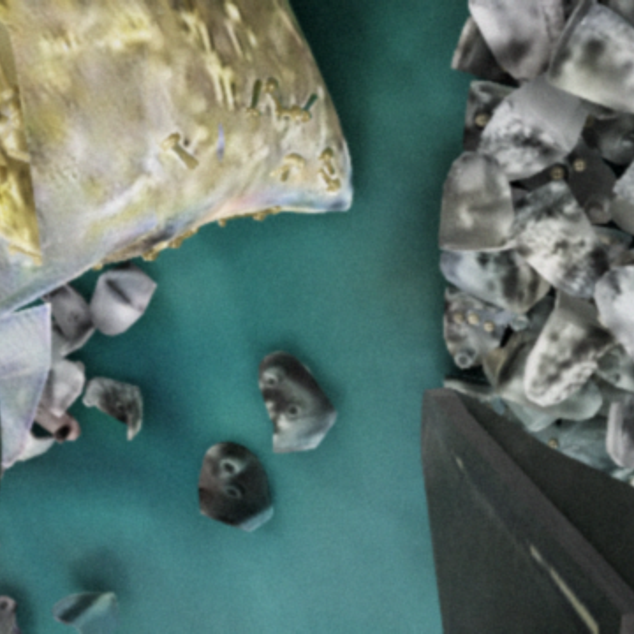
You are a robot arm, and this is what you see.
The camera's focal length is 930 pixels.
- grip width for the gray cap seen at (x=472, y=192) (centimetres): 1.6
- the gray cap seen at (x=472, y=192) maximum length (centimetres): 2.4
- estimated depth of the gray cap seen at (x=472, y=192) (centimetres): 22.3
